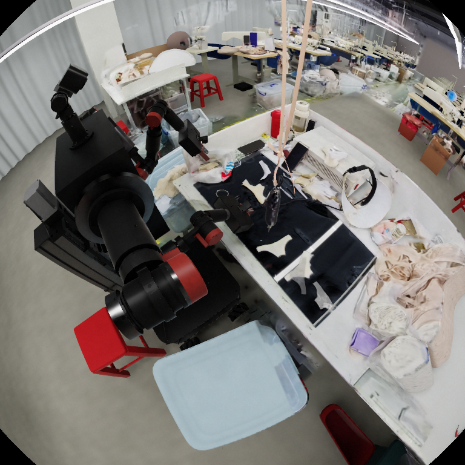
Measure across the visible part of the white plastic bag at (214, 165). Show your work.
Actual span ≈ 21.5 cm
Edges: (190, 169), (234, 163)
Span in the image = sqrt((234 - 190)^2 + (169 - 163)^2) = 44 px
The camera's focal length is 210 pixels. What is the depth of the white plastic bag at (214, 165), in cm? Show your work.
Depth = focal length * actual span / span in the image = 210 * 21.5 / 44 = 102.6 cm
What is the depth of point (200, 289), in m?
0.28
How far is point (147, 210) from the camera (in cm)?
41.2
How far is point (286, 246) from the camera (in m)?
0.79
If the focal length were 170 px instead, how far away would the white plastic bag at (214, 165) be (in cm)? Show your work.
Depth = focal length * actual span / span in the image = 170 * 21.5 / 44 = 83.1 cm
